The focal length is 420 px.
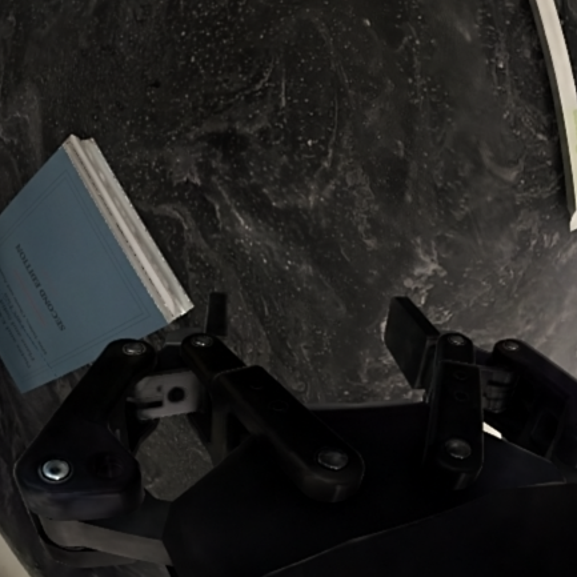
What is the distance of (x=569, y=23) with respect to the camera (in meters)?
0.18

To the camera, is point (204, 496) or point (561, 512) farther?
point (204, 496)

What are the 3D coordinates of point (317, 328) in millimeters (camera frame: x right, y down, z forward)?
(20, 28, 291)

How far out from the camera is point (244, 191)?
10.55 inches

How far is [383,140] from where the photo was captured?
0.24 metres

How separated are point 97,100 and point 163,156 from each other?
7.2 cm

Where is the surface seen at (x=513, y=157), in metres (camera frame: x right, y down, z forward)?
(0.136, -0.072, 0.220)

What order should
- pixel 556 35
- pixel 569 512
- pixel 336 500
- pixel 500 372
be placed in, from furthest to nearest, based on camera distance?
pixel 556 35
pixel 500 372
pixel 336 500
pixel 569 512

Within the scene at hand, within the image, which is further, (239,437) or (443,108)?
(443,108)

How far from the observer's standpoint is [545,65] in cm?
19.4

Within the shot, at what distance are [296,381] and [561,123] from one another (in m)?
0.25

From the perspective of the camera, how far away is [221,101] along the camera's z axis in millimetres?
249

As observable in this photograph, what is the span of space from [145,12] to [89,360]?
0.28m

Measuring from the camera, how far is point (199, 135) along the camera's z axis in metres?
0.26

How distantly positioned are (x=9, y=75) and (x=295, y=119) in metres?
0.26

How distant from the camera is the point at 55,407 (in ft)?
1.34

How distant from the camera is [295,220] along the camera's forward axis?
0.27m
